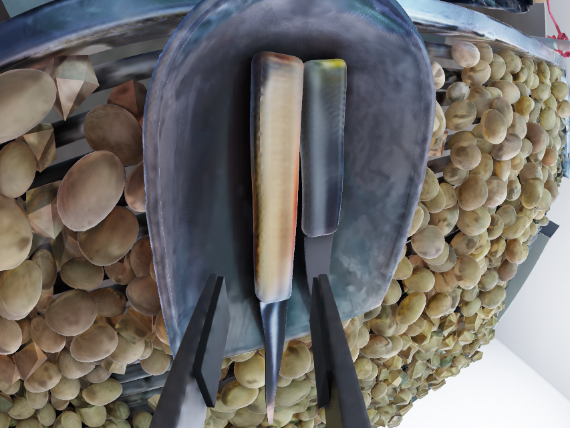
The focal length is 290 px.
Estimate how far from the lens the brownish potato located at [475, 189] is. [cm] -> 28.5 centimetres.
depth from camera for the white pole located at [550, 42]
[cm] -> 31.1 centimetres.
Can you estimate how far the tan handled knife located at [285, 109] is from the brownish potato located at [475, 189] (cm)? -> 25.2 centimetres.
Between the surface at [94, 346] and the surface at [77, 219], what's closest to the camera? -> The surface at [77, 219].
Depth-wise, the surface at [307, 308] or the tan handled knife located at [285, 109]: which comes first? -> The tan handled knife located at [285, 109].
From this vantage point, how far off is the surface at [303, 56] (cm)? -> 17.3 centimetres.
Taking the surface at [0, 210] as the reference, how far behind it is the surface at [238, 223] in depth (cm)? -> 8.5 centimetres.
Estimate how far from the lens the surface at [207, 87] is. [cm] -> 15.1 centimetres.
